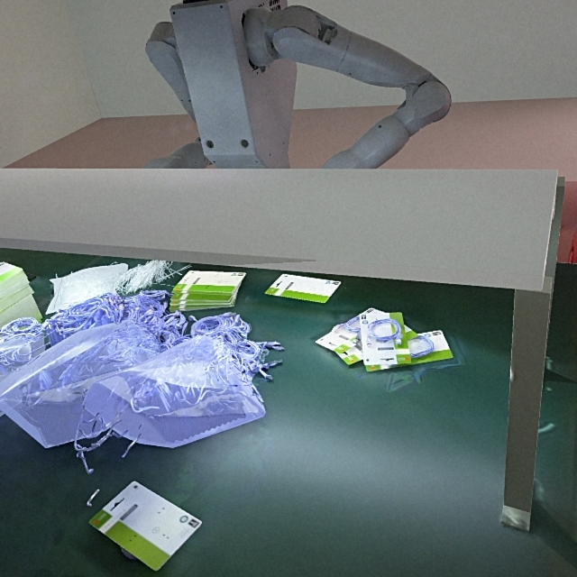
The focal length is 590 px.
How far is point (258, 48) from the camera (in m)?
1.64
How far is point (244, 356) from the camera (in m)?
1.36
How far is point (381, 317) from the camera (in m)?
1.38
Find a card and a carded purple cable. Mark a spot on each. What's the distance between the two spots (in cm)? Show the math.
Card: pixel (229, 282), depth ≈ 164.3 cm
Carded purple cable: pixel (398, 347), depth ≈ 128.8 cm
Difference in the image plane ≈ 42.8 cm
Depth difference = 164.3 − 128.8 = 35.5 cm
Total distance = √(difference in the image plane² + depth difference²) = √(42.8² + 35.5²) = 55.6 cm
